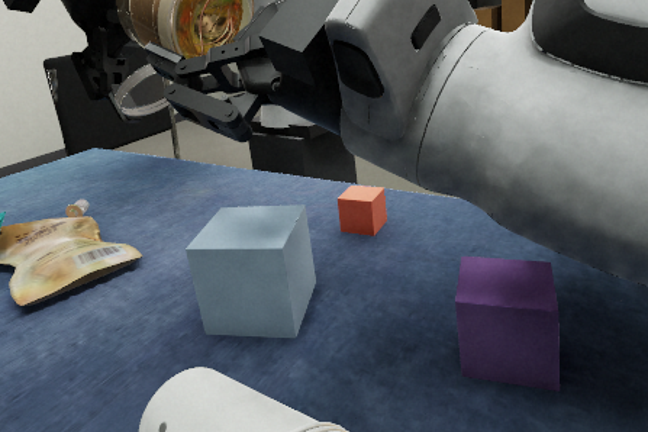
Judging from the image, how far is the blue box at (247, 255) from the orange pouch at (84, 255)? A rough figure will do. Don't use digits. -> twenty-two centimetres
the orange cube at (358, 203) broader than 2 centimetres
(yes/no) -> yes
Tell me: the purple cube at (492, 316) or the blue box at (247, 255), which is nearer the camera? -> the purple cube
